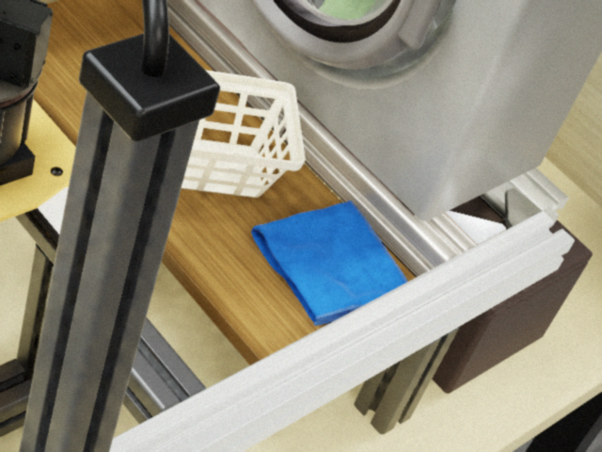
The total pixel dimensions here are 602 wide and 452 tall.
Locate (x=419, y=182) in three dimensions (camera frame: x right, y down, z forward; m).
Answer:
(0.096, -0.035, 1.072)

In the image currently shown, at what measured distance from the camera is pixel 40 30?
2.719 ft

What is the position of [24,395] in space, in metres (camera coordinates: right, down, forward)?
(-0.214, 0.132, 1.027)

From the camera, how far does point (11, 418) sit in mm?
1045

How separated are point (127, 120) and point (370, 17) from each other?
507mm

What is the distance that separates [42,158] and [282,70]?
0.287 meters

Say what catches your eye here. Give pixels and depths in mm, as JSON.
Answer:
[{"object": "white plastic basket", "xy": [234, 169], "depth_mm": 1073}, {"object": "blue cloth", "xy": [335, 251], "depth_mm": 1079}]

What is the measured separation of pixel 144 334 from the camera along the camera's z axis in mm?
936

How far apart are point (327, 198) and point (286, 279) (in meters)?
0.111

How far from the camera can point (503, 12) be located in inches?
37.21

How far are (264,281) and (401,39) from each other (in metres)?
0.218

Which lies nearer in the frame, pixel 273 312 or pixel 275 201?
pixel 273 312

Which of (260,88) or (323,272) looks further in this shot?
(260,88)

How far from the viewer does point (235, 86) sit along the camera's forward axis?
1.118 m

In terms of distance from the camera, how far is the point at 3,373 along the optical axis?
3.400 ft

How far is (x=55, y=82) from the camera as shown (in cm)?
114.7

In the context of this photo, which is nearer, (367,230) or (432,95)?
(432,95)

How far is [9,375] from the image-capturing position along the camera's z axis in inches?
40.81
